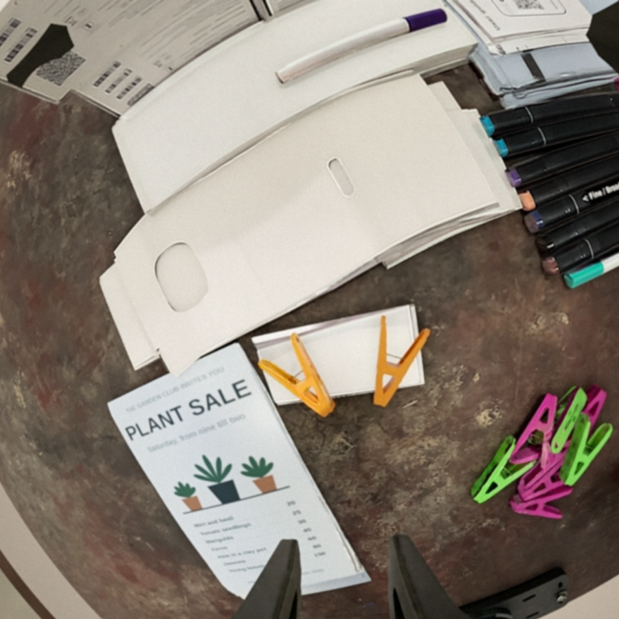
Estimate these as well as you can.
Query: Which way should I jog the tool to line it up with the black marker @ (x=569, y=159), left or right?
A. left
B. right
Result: B
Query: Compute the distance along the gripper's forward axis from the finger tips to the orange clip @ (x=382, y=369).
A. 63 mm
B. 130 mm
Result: B
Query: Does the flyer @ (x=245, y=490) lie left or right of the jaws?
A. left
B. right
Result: A
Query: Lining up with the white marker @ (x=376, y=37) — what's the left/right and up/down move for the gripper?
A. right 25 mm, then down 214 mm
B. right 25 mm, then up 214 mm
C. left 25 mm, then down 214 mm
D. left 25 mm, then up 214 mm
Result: B
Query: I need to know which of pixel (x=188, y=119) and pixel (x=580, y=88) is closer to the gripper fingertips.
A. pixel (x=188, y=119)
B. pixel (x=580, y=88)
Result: A
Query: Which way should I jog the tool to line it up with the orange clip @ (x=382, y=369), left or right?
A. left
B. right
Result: B
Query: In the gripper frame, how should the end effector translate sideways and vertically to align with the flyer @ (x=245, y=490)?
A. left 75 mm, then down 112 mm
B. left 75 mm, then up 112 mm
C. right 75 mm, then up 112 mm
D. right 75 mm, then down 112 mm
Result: A
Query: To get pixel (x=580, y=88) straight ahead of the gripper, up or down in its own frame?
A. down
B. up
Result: B
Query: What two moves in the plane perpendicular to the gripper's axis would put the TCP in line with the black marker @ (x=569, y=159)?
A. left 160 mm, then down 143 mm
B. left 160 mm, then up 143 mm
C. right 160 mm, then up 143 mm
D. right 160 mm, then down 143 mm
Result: C
